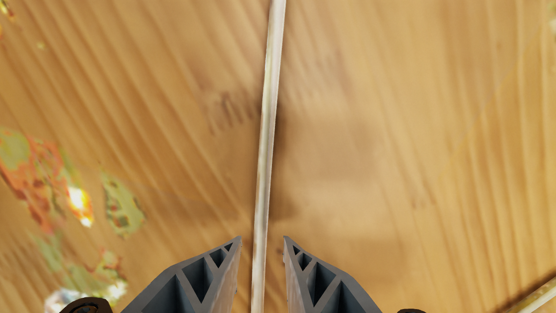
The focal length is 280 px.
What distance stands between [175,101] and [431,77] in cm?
10.5

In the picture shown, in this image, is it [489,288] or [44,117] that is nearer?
[44,117]

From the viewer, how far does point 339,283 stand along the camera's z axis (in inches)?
2.94

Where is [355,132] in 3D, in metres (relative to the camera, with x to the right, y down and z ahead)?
(0.033, -0.010, 0.121)

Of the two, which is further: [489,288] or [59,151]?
[489,288]

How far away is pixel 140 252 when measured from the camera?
0.132m

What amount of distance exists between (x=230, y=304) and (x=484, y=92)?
128 mm

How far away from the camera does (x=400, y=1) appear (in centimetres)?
11.0

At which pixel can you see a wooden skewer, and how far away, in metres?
(269, 130), 0.111 metres

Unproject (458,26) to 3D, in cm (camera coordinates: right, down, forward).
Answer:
(7.1, -5.1, 11.2)

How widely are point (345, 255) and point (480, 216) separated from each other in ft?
0.212

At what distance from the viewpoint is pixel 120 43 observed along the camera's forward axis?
11.1cm

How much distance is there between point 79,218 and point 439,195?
0.163m

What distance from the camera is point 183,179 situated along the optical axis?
0.408ft

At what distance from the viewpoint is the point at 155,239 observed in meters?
0.131

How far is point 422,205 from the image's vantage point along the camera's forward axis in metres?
0.130

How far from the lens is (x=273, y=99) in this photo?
0.109m
